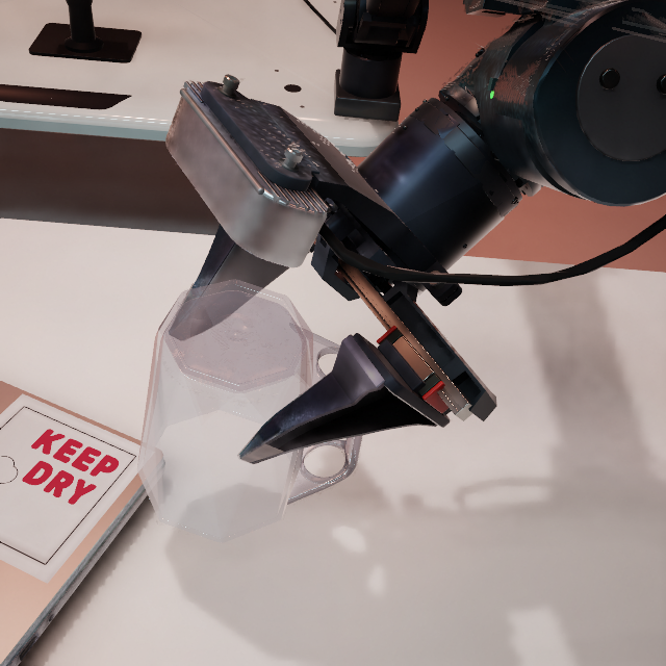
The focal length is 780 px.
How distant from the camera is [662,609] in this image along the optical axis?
0.421m

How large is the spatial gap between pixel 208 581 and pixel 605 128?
11.59 inches

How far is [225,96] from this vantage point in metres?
0.264

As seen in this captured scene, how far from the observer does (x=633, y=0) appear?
22.4cm

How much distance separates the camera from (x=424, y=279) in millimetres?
253

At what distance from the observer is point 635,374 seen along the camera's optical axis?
1.839ft

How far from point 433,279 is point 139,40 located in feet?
2.512

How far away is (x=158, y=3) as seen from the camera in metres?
0.993

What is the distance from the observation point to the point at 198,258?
0.605 m

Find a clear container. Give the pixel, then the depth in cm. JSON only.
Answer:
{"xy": [215, 331], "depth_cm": 32.2}

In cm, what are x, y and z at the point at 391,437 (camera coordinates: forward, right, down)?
(49.1, 3.7, 6.6)

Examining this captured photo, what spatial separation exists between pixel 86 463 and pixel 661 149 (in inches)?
12.78

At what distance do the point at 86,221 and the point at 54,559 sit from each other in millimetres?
709

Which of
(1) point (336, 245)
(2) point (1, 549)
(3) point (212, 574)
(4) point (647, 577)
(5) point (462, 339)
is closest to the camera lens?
(1) point (336, 245)

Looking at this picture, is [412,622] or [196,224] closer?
[412,622]

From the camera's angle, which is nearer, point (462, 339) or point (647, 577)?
point (647, 577)

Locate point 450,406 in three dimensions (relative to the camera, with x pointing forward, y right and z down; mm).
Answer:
(281, 42, 27)

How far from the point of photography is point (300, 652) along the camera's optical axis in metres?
0.381
